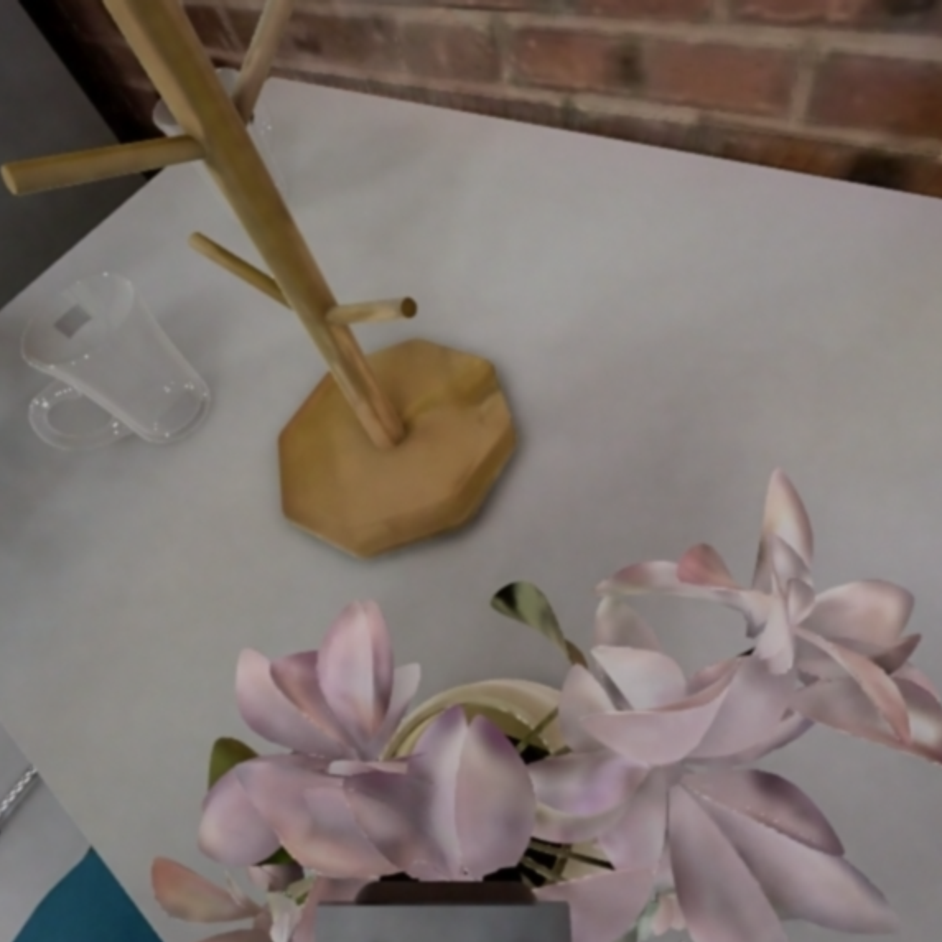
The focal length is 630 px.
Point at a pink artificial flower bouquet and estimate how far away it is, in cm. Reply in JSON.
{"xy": [646, 825], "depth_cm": 15.1}
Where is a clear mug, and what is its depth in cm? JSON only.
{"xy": [114, 364], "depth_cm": 39.3}
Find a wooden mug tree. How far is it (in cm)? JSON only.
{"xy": [396, 463], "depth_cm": 40.2}
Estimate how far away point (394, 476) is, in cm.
39.7
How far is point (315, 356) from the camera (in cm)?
48.3
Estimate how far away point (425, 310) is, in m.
0.480
